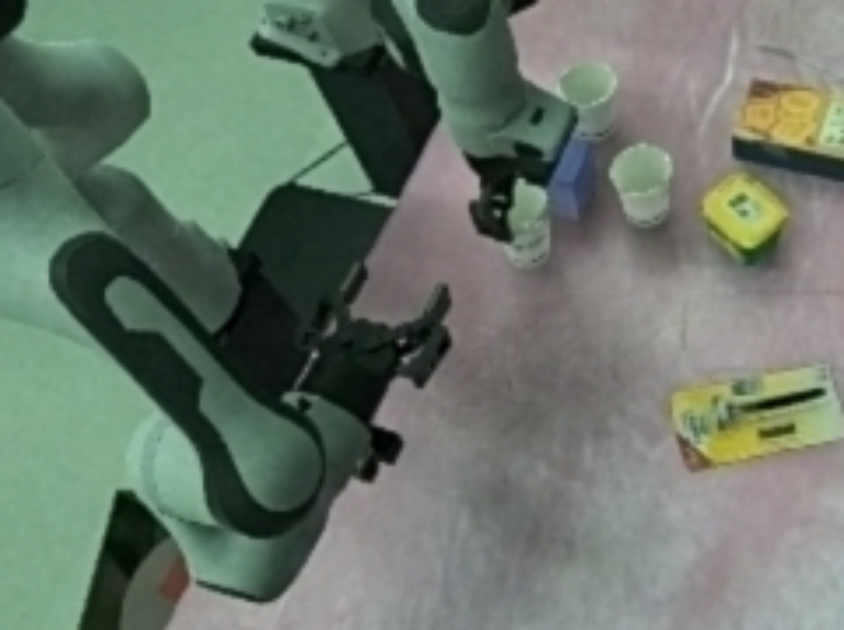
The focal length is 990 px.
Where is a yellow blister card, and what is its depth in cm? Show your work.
Pixel: (709, 439)
Opposite edges: (676, 433), (839, 398)
Span in pixels = sqrt((839 - 676)**2 + (433 - 398)**2) = 167 px
True span ~ 18.7 cm
Distance = focal length * true span / span in pixels = 990 * 18.7 / 167 = 110.9 cm
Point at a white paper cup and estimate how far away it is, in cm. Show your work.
Pixel: (635, 166)
Opposite edges: (631, 147), (661, 219)
Span in pixels = sqrt((661 - 631)**2 + (219 - 147)**2) = 78 px
True span ~ 9.6 cm
Distance = focal length * true span / span in pixels = 990 * 9.6 / 78 = 121.8 cm
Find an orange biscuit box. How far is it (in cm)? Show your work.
Pixel: (824, 148)
Opposite edges: (810, 174), (828, 91)
Span in pixels = sqrt((828 - 810)**2 + (174 - 91)**2) = 85 px
True span ~ 10.6 cm
Distance = focal length * true span / span in pixels = 990 * 10.6 / 85 = 123.5 cm
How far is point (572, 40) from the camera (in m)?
1.425
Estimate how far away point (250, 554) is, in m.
0.806
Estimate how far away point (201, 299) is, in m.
1.242
